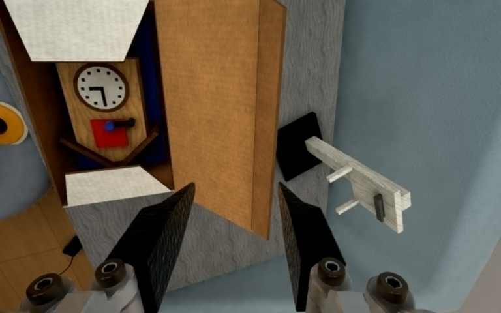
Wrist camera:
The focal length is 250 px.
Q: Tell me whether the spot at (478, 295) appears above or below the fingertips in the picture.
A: below
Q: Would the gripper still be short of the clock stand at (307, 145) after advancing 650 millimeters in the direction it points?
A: no
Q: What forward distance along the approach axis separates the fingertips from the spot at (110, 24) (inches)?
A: approx. 5 inches
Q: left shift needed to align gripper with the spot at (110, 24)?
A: yes
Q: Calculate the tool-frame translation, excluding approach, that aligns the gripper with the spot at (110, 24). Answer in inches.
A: 4 inches left, 3 inches up
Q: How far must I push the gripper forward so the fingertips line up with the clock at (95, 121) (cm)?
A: approx. 14 centimeters
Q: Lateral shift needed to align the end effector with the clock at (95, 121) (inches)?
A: 6 inches left
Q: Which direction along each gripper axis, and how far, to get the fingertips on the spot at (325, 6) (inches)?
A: 5 inches right, 5 inches up, 14 inches forward
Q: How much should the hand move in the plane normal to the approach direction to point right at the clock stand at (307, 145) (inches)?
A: 5 inches right, 4 inches down
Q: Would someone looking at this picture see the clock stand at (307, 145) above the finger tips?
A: yes
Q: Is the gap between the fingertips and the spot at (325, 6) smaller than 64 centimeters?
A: yes
